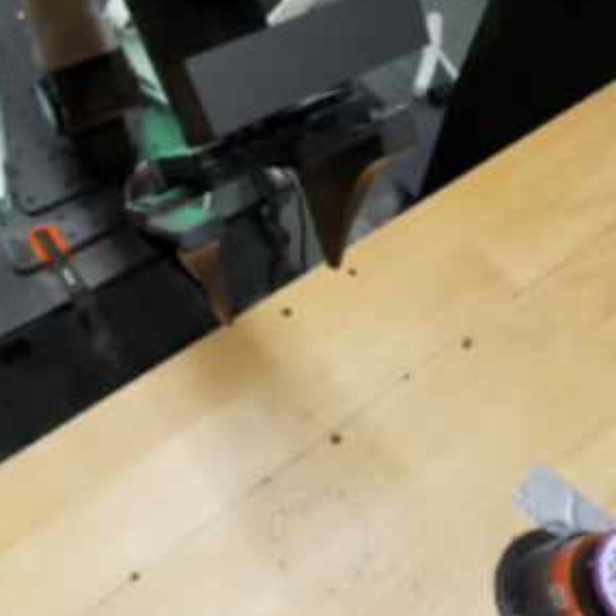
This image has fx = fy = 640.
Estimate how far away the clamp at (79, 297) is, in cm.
65.2
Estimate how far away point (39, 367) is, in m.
1.38
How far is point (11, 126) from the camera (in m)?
0.70
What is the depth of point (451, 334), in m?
0.62
